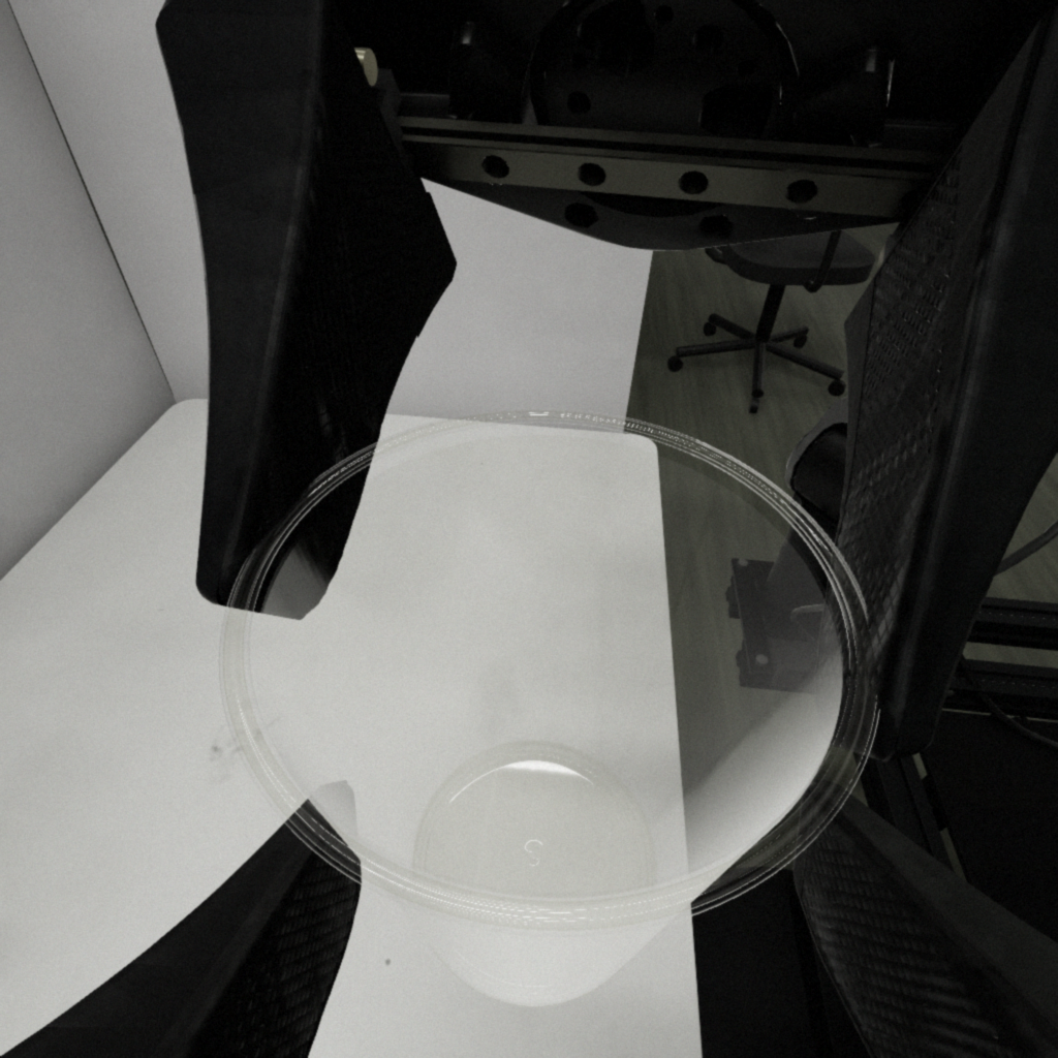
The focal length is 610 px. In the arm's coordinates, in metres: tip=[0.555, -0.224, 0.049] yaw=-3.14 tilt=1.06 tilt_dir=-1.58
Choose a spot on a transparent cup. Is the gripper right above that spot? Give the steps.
Transparent cup: at (447, 738)
Going straight down, the gripper lands at: (565, 879)
Gap right in the picture ≈ -0.027 m
Gap up in the picture ≈ 0.024 m
Picture right, in the arm's axes = (cos(yaw), sin(yaw)) = (cos(-3.14), sin(-3.14)) = (-1.000, -0.002)
Picture up, in the arm's axes = (-sin(yaw), cos(yaw)) = (0.002, -1.000)
Move = gap right × picture right + gap up × picture up = -0.027 × (-1.000, -0.002) + 0.024 × (0.002, -1.000) = (0.027, -0.024) m
New position = tip + move = (0.555, -0.224) + (0.027, -0.024) = (0.582, -0.248) m
Length of the move = √(0.027² + (-0.024)²) = 0.036 m
Lined up (within 0.02 m)? 0.036 ≥ 0.02, so no
